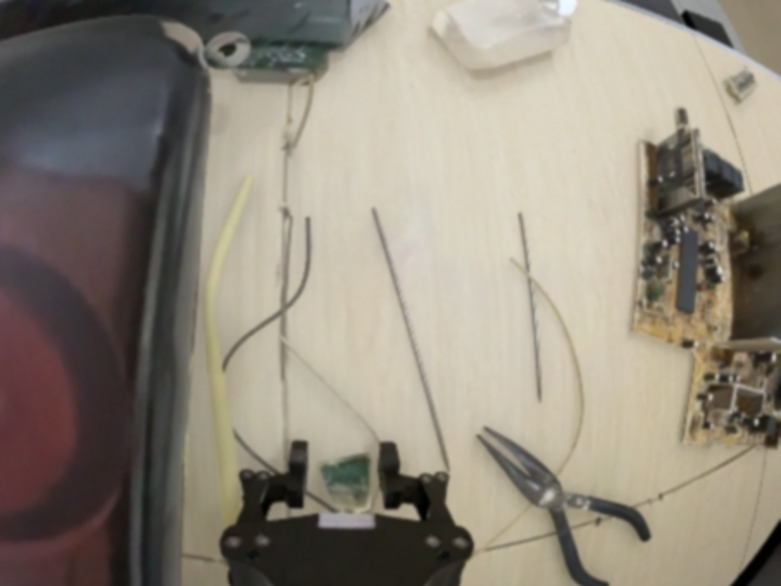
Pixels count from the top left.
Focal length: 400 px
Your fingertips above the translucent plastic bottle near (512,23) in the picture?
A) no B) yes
A
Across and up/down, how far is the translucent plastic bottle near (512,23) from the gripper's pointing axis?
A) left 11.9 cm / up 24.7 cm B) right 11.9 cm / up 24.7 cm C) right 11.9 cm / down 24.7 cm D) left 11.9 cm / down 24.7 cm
B
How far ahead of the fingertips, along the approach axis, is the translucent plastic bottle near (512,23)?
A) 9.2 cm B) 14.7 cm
A
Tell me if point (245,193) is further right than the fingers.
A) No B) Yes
A
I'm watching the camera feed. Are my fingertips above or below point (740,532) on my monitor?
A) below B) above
B
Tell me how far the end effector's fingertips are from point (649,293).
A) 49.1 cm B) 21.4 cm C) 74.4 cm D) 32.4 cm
B
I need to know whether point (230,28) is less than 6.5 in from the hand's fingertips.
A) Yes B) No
B
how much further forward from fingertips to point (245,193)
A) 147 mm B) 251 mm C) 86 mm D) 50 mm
D
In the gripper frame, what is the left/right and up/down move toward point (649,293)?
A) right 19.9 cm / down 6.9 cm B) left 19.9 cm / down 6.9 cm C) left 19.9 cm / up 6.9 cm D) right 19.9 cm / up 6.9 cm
D
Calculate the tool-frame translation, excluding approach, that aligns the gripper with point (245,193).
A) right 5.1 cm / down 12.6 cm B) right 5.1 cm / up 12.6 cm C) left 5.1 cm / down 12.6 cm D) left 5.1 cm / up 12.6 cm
D
